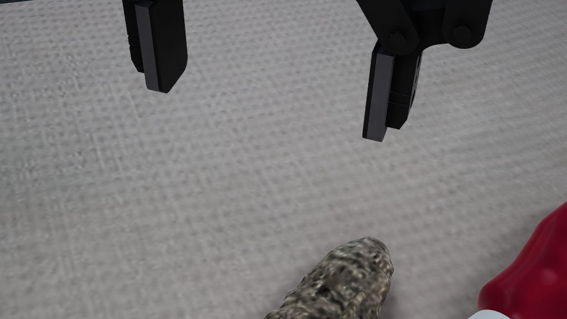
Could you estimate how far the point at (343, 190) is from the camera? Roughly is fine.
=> Roughly 47 cm.
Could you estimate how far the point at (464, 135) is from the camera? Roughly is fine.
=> Roughly 52 cm.
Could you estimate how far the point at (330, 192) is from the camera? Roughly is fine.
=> Roughly 47 cm.
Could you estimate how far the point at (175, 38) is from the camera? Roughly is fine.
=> Roughly 27 cm.
